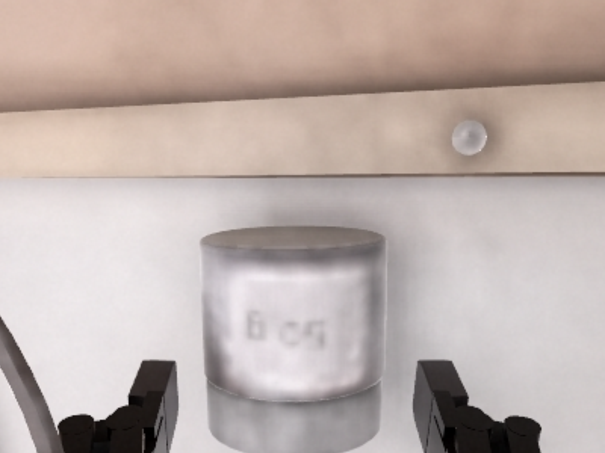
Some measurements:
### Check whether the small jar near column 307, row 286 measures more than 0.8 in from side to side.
Yes.

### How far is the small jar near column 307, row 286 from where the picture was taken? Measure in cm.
The camera is 17 cm from the small jar near column 307, row 286.

